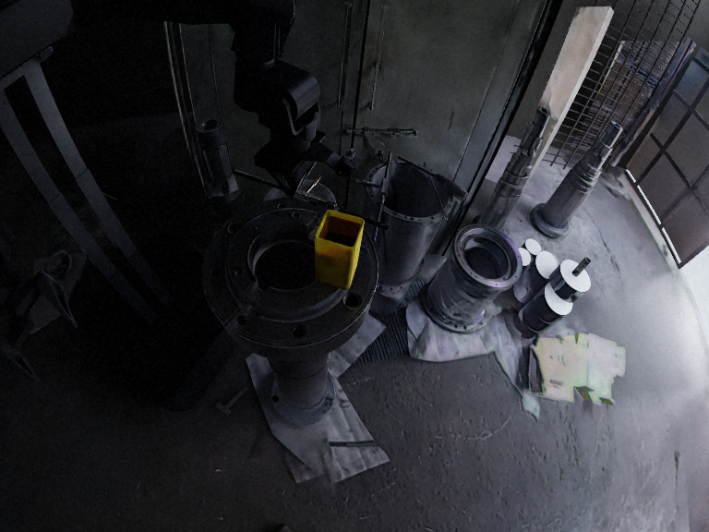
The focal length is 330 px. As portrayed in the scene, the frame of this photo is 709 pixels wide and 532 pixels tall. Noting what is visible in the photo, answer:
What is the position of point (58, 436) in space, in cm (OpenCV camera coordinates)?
(-140.2, 80.7, 96.9)

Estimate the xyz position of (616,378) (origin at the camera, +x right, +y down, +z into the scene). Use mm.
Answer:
(1501, 643, 1406)

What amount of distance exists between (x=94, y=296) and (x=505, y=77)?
6.876 ft

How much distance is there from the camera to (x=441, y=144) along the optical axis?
1127mm

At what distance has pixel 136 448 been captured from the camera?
104.3 cm

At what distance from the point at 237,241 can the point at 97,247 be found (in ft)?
1.99

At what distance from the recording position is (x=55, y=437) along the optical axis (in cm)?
96.2

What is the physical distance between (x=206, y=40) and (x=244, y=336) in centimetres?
89.0

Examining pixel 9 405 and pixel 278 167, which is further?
pixel 9 405

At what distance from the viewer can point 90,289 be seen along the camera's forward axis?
1.41 m

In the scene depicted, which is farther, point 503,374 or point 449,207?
point 503,374

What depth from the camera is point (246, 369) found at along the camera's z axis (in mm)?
1314

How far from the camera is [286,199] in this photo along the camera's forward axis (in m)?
0.57

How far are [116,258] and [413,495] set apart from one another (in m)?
1.89

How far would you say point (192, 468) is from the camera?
1048mm

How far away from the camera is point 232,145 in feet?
3.69
